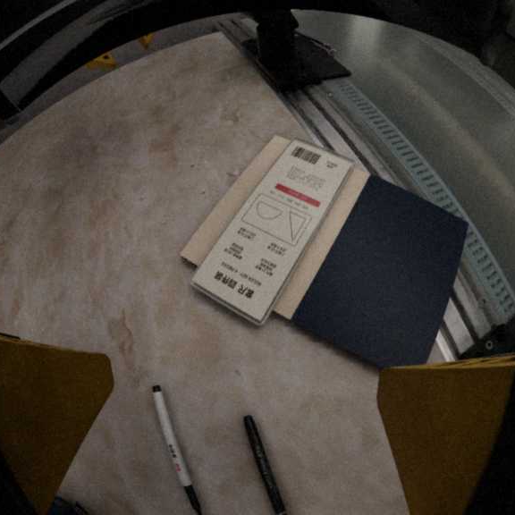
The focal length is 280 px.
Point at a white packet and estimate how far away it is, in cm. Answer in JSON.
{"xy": [249, 286], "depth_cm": 23.9}
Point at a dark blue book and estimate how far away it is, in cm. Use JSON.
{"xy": [397, 240], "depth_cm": 26.0}
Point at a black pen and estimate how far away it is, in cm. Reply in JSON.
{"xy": [254, 440], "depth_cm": 19.5}
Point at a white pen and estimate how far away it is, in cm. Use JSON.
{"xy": [185, 485], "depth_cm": 17.5}
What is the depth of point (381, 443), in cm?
20.1
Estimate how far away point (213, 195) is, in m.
0.297
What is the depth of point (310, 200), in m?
0.273
